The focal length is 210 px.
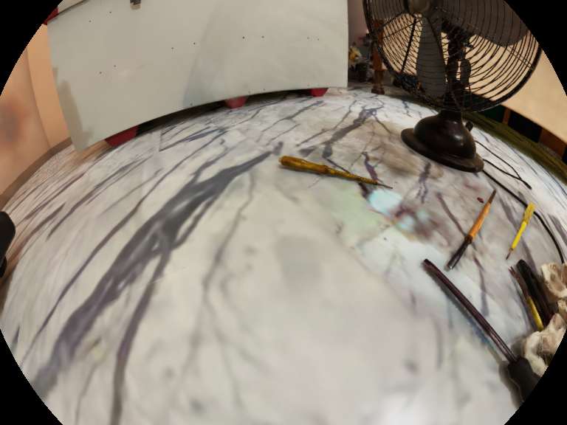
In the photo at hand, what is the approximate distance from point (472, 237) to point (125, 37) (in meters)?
0.974

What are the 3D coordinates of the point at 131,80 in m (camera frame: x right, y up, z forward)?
(-0.512, 0.447, 0.482)

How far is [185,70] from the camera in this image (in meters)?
0.565

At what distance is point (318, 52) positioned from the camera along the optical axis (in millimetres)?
742

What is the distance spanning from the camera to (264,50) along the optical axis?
25.54 inches

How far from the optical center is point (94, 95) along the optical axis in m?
0.431

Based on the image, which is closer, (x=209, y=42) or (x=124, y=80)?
(x=124, y=80)

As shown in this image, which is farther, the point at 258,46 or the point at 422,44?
the point at 258,46

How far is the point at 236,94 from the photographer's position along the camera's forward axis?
713 mm

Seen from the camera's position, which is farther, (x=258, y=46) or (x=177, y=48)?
(x=258, y=46)

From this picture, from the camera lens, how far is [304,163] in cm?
30.9

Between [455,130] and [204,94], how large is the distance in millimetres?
779

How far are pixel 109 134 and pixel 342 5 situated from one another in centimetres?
114.3

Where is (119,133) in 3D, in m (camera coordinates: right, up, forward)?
(-0.594, 0.285, 0.568)

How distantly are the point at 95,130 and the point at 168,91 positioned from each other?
307 millimetres

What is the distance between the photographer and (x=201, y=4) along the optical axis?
1.413 ft

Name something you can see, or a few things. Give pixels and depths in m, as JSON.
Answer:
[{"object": "black wire fan cage", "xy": [368, 3], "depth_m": 0.323}, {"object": "black table fan", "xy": [435, 137], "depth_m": 0.344}, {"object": "yellow screwdriver", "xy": [518, 236], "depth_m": 0.164}, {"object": "long screwdriver", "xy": [468, 306], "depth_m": 0.119}]

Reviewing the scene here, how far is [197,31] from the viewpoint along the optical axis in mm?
494
